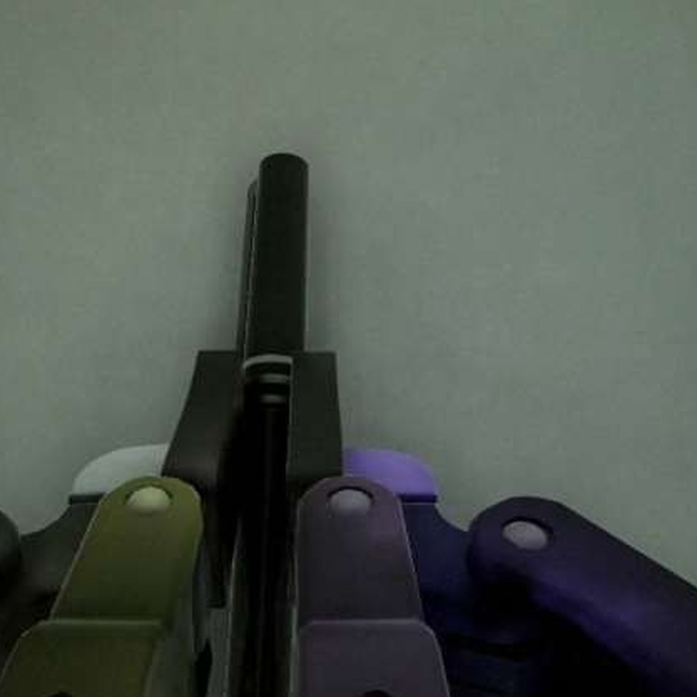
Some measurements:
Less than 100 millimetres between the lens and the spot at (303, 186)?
no
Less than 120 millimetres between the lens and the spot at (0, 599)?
yes
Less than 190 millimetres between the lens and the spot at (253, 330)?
yes
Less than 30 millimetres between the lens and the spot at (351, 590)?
no
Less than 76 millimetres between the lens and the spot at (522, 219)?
no
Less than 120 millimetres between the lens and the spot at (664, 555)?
no
